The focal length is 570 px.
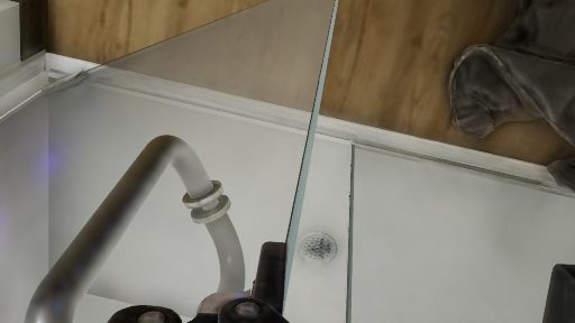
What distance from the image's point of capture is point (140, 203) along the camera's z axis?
0.315 meters

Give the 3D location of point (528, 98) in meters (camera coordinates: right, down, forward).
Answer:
(0.511, -0.135, 1.206)

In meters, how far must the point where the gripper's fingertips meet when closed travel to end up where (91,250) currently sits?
0.156

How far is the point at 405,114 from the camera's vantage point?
1.358 m

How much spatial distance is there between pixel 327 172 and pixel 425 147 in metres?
0.248

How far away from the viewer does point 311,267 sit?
1580mm

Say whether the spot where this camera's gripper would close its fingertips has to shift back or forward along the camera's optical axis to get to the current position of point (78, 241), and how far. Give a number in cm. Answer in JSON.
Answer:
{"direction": "forward", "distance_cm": 9.5}

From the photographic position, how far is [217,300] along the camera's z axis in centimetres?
13.0

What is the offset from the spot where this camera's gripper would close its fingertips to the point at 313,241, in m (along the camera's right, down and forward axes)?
(0.035, 0.184, 1.368)

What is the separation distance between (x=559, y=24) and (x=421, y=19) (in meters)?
0.277

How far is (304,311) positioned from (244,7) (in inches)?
34.62

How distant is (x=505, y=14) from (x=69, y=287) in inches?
47.20

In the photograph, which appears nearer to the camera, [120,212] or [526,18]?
[120,212]

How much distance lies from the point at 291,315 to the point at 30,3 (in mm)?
1070

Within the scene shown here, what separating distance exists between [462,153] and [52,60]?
102.4cm

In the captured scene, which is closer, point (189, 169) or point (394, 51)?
point (189, 169)

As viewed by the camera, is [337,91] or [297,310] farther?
[297,310]

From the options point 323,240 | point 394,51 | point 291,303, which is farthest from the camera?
point 291,303

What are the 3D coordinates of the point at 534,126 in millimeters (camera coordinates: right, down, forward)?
(579, -83, 1334)

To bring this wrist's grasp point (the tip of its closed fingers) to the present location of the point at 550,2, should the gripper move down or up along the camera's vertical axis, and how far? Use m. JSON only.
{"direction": "up", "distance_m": 0.349}

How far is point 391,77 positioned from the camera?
1321 mm

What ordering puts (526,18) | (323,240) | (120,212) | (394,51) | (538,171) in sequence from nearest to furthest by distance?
(120,212) < (526,18) < (394,51) < (538,171) < (323,240)

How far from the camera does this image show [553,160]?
1.368 metres

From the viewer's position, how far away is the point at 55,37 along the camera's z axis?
1371mm

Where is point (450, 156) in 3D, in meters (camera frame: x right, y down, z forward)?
(0.398, -0.012, 1.385)

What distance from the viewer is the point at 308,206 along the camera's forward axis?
4.898 ft

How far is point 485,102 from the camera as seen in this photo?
1.297m
